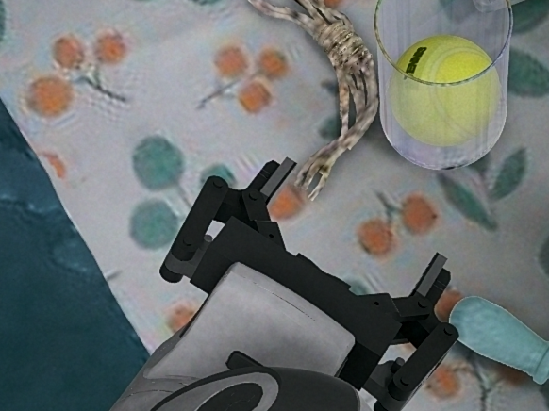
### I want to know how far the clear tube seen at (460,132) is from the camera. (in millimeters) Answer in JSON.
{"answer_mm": 1159}

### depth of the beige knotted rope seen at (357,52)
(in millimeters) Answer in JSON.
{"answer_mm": 1245}

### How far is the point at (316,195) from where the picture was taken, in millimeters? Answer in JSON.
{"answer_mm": 1223}

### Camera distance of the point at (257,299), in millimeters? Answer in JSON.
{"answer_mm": 847}

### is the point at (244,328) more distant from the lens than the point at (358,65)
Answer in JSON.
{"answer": false}

